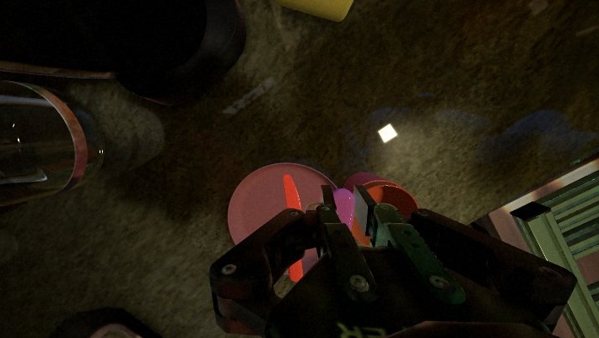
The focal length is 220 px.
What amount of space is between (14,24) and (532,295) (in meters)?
0.393

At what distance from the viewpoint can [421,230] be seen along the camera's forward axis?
116mm

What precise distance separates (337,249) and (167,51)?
1.058 ft

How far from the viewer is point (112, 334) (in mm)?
357

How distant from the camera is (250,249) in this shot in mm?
91

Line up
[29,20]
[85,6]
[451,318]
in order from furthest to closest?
[85,6] > [29,20] > [451,318]

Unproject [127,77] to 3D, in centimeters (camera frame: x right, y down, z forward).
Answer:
(-23.2, -12.4, 28.7)

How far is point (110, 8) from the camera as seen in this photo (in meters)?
0.266

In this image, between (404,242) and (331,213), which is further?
(331,213)

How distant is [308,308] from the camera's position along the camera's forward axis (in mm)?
68

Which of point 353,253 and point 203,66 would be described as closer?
point 353,253

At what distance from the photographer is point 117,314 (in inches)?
15.43

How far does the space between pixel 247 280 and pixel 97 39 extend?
0.379 meters

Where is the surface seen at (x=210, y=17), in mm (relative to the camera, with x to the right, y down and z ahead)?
(-112, -189, 268)

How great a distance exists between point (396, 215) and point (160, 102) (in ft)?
1.114

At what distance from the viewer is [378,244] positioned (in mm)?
116

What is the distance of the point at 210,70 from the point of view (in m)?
0.288
